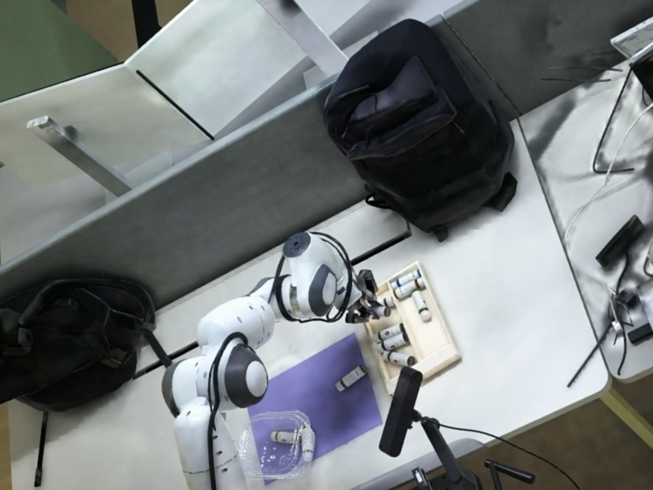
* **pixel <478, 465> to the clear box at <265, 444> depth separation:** 0.6 meters
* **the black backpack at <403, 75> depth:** 3.0 meters
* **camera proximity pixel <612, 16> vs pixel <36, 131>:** Pixel <612, 16>
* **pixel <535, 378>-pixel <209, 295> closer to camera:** Pixel <535, 378>
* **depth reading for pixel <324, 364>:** 3.3 meters
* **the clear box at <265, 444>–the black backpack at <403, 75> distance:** 0.9 meters
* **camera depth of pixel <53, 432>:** 3.7 meters
